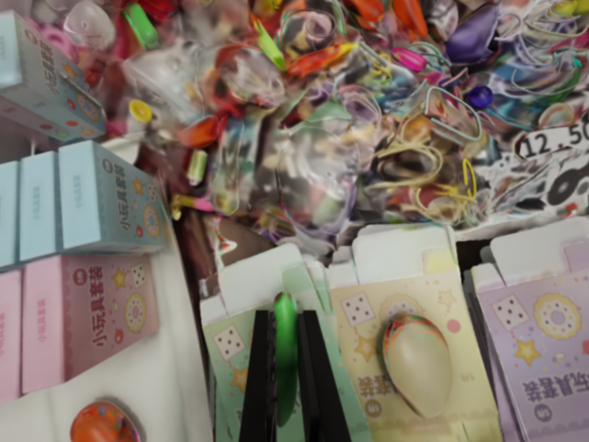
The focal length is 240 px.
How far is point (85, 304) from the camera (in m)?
0.14
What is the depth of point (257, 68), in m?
0.18
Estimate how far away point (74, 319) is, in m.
0.13
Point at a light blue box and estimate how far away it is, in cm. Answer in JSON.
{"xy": [93, 191], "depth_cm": 14.1}
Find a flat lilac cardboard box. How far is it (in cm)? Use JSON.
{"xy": [579, 344], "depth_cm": 14.9}
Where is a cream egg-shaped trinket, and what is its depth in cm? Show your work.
Location: (422, 367)
Edge pixels: (390, 377), (450, 354)
Size in the image = sqrt((450 - 390)^2 + (377 - 354)^2) = 64 px
Actual size: about 3.7 cm
Depth = focal length * actual size / size in the image = 240 * 3.7 / 64 = 13.9 cm
